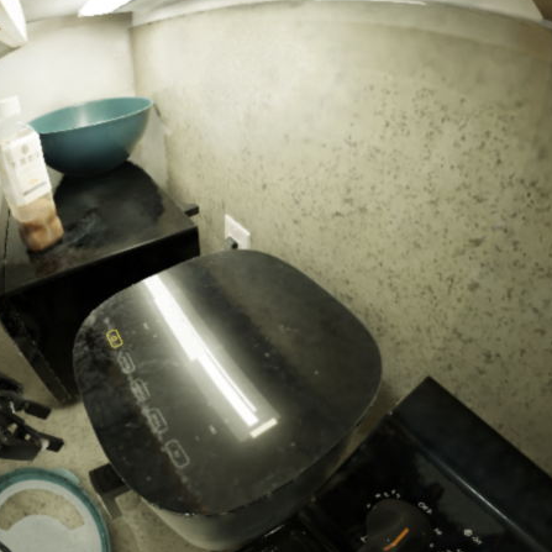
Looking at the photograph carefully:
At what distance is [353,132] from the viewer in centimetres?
27.1

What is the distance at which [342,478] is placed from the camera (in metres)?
0.234

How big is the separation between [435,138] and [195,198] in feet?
1.592

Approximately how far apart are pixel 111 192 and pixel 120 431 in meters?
0.456

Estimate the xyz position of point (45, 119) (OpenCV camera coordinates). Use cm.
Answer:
(-53.2, -35.2, 57.8)

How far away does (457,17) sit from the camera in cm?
15.2

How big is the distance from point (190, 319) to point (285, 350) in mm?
95

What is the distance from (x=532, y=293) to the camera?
0.191 meters

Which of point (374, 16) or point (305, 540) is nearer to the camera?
point (374, 16)

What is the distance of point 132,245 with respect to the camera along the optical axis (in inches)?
16.67

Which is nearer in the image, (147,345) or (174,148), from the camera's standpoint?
(147,345)

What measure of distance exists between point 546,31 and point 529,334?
0.682 ft

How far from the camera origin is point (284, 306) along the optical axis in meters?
0.329

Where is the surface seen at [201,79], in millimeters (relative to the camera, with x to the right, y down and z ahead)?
(-111, -297, 438)

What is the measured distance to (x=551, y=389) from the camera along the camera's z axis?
19.3 centimetres

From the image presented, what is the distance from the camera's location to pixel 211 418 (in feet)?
0.781

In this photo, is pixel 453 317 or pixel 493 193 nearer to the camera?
pixel 493 193
